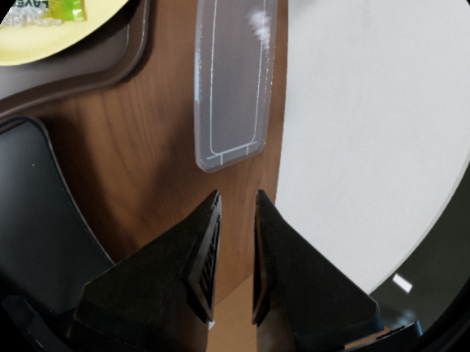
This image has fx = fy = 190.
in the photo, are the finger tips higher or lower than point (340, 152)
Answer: The finger tips are lower in the photo.
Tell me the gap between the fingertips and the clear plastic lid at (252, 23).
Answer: It's 250 millimeters.
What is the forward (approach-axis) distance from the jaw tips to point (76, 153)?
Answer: Still 43 millimeters.
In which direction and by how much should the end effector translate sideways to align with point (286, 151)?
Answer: About 92 millimeters to the right.
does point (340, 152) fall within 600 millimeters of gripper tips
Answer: yes
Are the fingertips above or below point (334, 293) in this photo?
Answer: In the photo, the fingertips are above point (334, 293).
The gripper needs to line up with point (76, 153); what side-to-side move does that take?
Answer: My estimate is 154 millimeters to the left.
